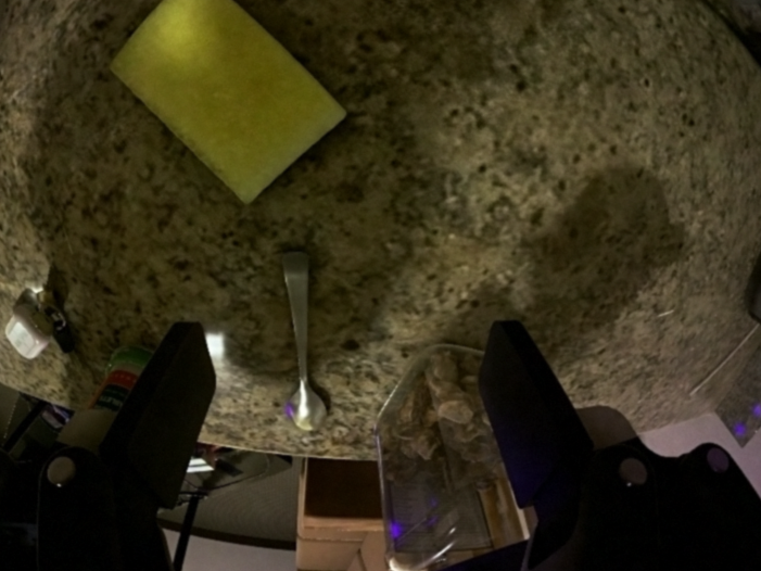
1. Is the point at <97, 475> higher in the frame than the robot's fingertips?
No.
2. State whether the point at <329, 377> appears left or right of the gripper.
My answer: left.
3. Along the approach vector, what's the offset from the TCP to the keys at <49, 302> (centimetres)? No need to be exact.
11 centimetres ahead.
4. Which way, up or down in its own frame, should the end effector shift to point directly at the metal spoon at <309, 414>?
It's down.
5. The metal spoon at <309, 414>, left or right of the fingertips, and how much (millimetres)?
Just about 31 millimetres left.
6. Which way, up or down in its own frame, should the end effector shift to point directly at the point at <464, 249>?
In the gripper's frame, pointing straight at the point at <464, 249> requires the gripper to move down.
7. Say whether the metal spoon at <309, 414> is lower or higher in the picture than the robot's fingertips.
In the picture, the metal spoon at <309, 414> appears lower than the robot's fingertips.
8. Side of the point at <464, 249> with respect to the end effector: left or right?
Easy: right.
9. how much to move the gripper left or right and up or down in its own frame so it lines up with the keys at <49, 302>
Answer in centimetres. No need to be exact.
It's 25 centimetres left and 6 centimetres down in the gripper's frame.
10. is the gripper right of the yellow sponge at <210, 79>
Yes.
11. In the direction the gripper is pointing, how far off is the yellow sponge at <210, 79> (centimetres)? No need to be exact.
10 centimetres ahead.
